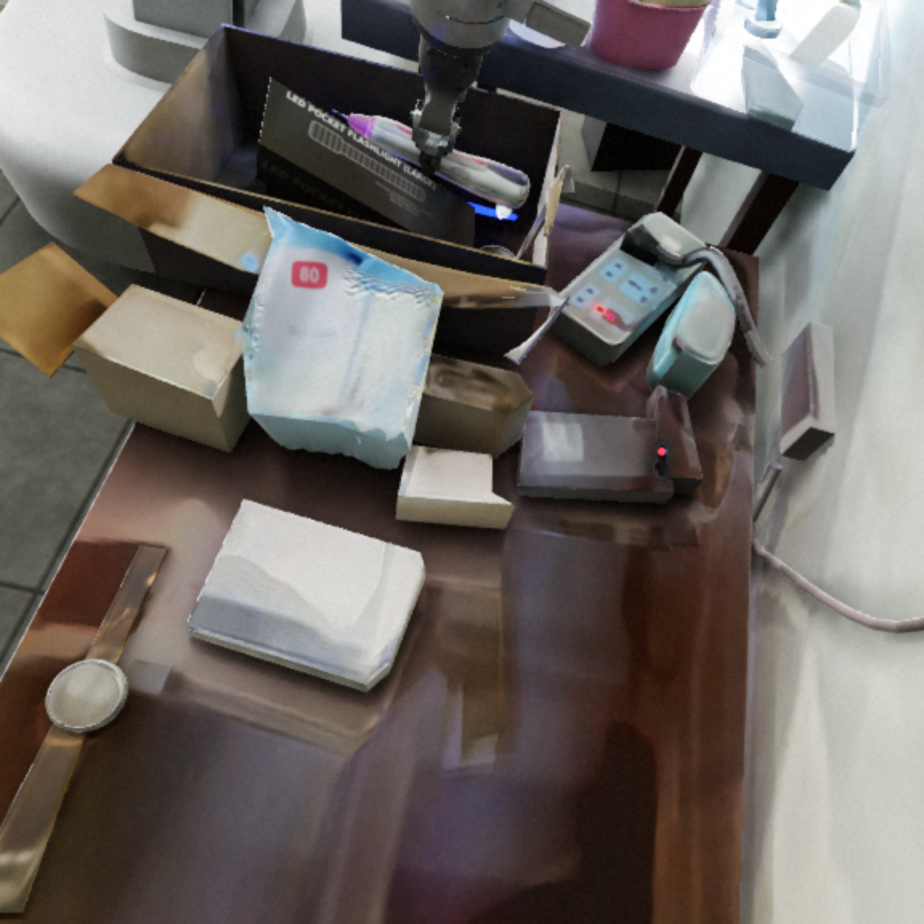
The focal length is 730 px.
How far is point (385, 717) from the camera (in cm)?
52.6
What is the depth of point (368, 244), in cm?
58.8
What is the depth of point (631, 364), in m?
0.72
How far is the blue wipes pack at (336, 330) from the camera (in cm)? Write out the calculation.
True span ≈ 16.5 cm
Edges: (310, 452), (354, 247)
Span in the image = √((354 − 310)² + (452 − 247)²) = 210 px
Depth = focal length × true span / span in the image = 730 × 16.5 / 210 = 57.4 cm
